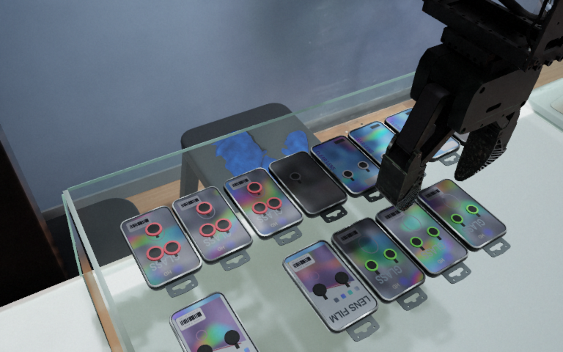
Question: Depth estimate for point x=268, y=176, please.
Answer: Around 57.3 cm

Question: Tell me the distance from the viewpoint to the packet located at x=376, y=270.
Answer: Around 48.6 cm

Question: Any idea how far point x=336, y=166 is from point x=424, y=202?
Answer: Around 10.7 cm

Question: What's the z-distance of point x=5, y=192 from the camera?
Answer: Around 81.6 cm

Question: Say which is more distant from the camera: point x=238, y=218 or point x=503, y=67.
Answer: Point x=238, y=218

Question: Find the depth of point x=502, y=50.
Answer: Around 33.6 cm

